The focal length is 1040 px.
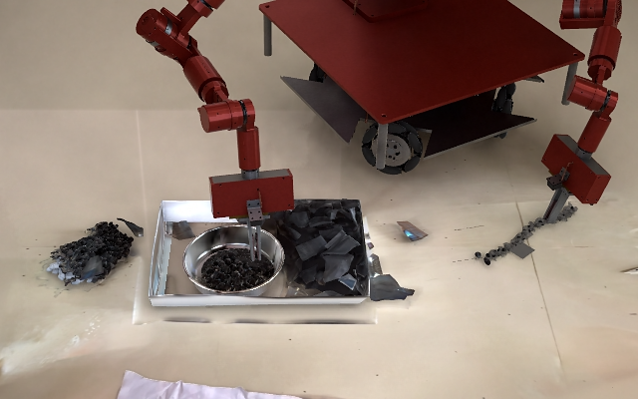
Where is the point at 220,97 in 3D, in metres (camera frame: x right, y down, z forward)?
(-0.190, -0.198, 2.019)

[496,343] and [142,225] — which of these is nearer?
[496,343]

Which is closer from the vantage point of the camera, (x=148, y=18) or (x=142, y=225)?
(x=148, y=18)

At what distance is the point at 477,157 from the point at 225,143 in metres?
0.62

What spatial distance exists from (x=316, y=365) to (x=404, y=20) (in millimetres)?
921

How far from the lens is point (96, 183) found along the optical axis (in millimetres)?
2437

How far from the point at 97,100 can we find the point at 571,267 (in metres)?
1.27

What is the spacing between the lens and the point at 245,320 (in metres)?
2.11

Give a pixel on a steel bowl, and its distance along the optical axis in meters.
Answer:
(197, 251), 2.228 meters

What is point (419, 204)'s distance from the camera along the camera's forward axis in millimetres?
2404

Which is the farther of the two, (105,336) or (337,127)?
(337,127)

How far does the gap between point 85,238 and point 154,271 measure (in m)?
0.17

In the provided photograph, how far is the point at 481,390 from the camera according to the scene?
6.496 ft

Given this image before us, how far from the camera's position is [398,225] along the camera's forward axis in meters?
2.35

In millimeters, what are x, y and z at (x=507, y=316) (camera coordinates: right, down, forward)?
(386, 239, 2133)

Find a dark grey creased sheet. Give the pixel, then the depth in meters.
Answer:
(338,242), 2.189 meters

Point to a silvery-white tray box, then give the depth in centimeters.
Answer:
[167, 247], 226.4 centimeters

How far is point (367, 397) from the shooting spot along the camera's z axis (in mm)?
1960

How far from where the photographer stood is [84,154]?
8.276ft

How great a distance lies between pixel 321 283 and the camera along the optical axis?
2.15 m

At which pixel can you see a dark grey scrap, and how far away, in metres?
(379, 293), 2.161 metres
